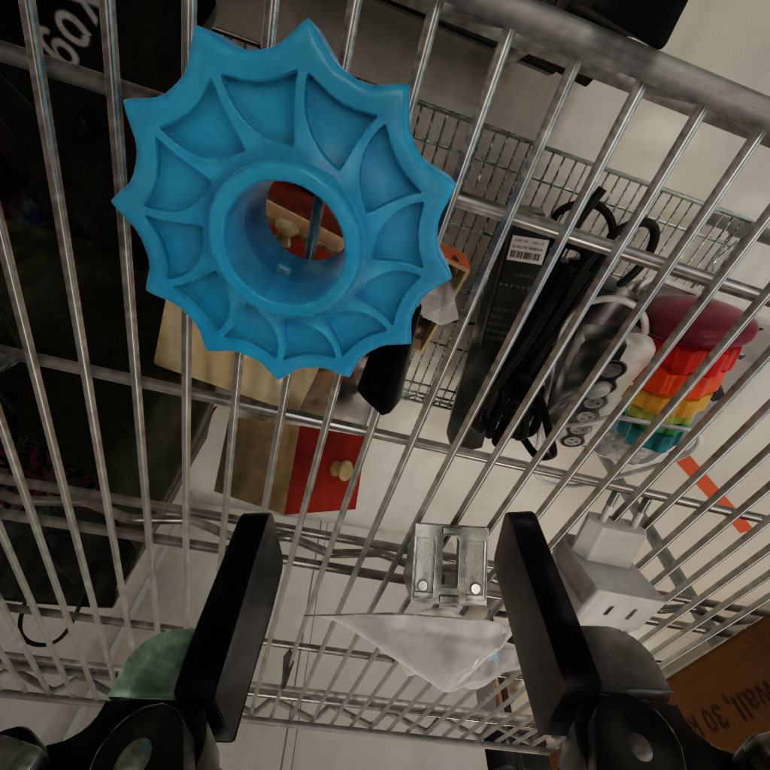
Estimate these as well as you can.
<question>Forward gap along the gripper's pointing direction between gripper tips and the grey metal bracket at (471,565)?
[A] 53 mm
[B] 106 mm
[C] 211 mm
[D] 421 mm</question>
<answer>A</answer>
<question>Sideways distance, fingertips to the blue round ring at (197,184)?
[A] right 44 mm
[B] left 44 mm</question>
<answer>B</answer>
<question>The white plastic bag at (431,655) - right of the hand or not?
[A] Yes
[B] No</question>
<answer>A</answer>
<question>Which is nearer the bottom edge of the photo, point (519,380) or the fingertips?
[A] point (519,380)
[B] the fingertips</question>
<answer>B</answer>
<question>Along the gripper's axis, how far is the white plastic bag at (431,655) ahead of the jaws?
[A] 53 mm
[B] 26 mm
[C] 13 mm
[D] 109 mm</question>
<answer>B</answer>
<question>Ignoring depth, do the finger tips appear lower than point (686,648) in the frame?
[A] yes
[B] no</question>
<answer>B</answer>
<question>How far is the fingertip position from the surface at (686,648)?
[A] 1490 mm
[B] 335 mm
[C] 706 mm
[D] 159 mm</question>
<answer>B</answer>
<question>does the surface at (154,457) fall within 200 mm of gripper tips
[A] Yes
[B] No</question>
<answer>B</answer>
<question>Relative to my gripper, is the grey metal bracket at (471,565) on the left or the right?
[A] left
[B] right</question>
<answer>B</answer>
